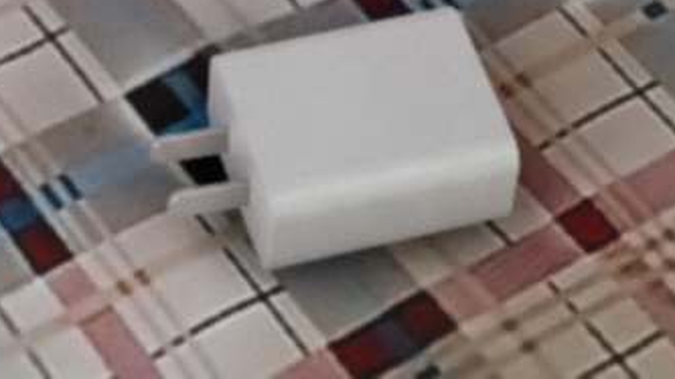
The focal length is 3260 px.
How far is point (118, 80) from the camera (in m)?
0.601
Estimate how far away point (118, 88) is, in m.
0.599
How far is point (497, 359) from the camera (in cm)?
56.4
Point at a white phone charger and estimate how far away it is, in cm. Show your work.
Location: (317, 120)
Edge pixels: (307, 36), (356, 251)
Size in the image = √((356 - 307)² + (251 - 36)²) = 221 px
Real size ≈ 3.9 cm
Distance from the camera = focal length × real size / size in the image = 3260 × 3.9 / 221 = 57.5 cm
